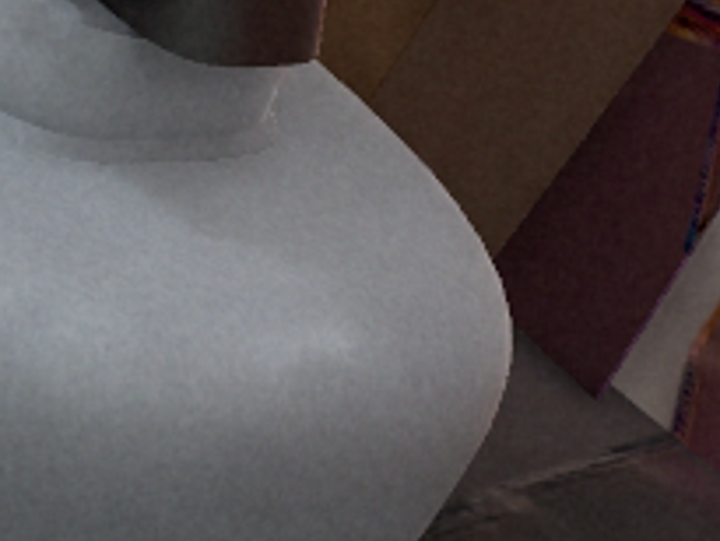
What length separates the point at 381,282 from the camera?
373.4 centimetres

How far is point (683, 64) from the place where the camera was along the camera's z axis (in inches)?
172.82

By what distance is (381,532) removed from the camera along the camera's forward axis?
3754 millimetres

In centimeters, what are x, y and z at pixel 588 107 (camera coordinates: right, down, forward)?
(13.9, -9.9, 433.9)

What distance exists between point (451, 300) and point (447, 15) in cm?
32.6

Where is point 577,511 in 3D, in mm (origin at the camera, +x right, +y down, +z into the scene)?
(131, 145, 4288)

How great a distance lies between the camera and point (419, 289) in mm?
3757

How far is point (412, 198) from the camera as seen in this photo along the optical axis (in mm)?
3850

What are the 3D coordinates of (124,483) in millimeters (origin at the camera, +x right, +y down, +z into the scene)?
(-118, 106, 3562)

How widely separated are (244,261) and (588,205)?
2.606ft

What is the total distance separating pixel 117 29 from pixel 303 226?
0.165 metres

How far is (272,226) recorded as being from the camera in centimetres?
371.9

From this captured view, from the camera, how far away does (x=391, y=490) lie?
146.72 inches

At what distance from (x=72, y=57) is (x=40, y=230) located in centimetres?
10.8

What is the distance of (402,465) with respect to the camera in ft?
12.205

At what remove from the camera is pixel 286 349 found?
3.629 metres
